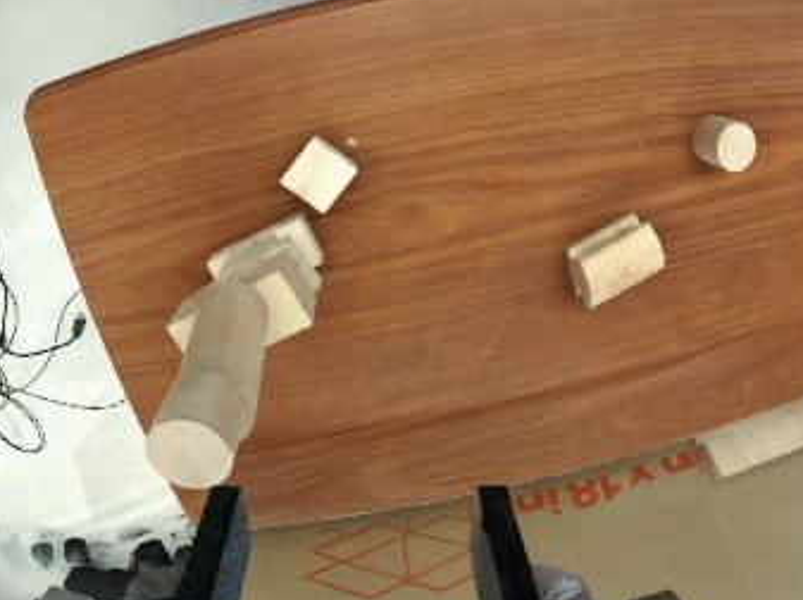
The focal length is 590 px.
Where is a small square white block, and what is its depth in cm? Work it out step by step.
Position in the image: (322, 165)
Opposite edges: (302, 197), (337, 150)
Apparent span = √((337 − 302)² + (197 − 150)²) = 59 px
Physical span ≈ 3.1 cm
Distance from the camera = focal length × physical span / apparent span = 590 × 3.1 / 59 = 31.0 cm
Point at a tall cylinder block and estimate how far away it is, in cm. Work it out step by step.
Position in the image: (225, 325)
Opposite edges: (184, 352), (261, 363)
Apparent span = √((261 − 184)² + (363 − 352)²) = 78 px
Physical span ≈ 3.0 cm
Distance from the camera = focal length × physical span / apparent span = 590 × 3.0 / 78 = 22.7 cm
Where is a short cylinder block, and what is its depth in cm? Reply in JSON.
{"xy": [730, 146], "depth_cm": 28.6}
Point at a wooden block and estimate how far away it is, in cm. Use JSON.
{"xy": [635, 251], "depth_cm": 30.8}
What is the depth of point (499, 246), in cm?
33.8
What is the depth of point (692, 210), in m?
0.331
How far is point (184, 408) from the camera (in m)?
0.173
